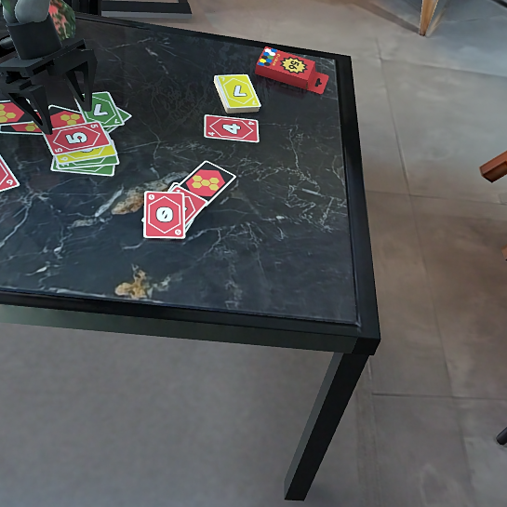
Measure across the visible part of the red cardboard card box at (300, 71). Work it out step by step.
True size ≈ 12.8 cm
Endpoints: (258, 59), (327, 80)
Apparent size = sqrt((327 - 258)^2 + (80 - 59)^2) = 72 px
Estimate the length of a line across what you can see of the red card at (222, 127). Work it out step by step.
True size ≈ 8.7 cm
Endpoints: (203, 125), (258, 131)
Apparent size = sqrt((258 - 203)^2 + (131 - 125)^2) = 55 px
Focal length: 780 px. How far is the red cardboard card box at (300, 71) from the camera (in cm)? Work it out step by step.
Depth = focal length * true size / apparent size = 780 * 12.8 / 72 = 138.7 cm
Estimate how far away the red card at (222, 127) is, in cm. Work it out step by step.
Depth = focal length * true size / apparent size = 780 * 8.7 / 55 = 123.4 cm
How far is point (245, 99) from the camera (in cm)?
128.6
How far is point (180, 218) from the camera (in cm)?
108.7
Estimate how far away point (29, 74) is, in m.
0.98
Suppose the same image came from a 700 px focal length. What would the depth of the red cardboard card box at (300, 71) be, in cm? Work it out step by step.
Depth = focal length * true size / apparent size = 700 * 12.8 / 72 = 124.4 cm
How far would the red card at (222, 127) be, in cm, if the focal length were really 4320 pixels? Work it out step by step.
Depth = focal length * true size / apparent size = 4320 * 8.7 / 55 = 683.3 cm
